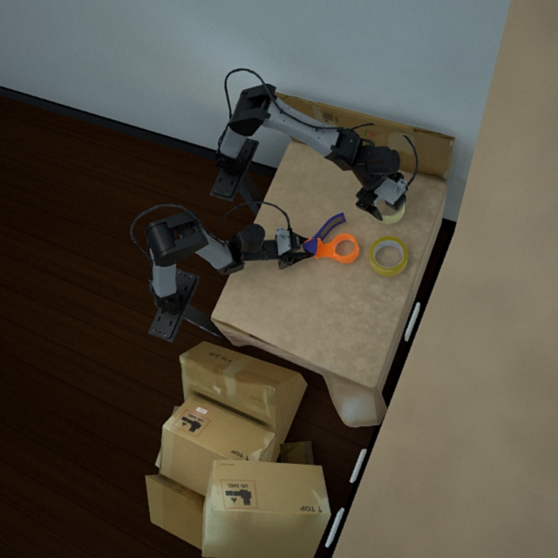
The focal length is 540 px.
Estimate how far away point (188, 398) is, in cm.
175.5
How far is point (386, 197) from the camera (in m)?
1.368
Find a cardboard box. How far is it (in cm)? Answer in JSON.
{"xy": [259, 382], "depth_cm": 162.1}
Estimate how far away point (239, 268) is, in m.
1.467
